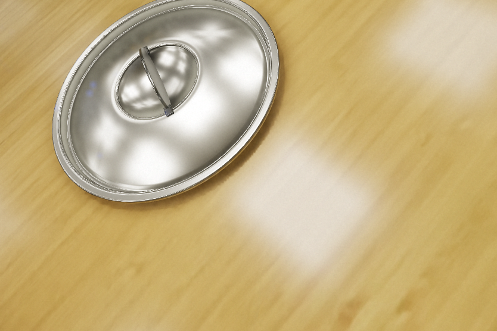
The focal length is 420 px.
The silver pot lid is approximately 120 mm in width.
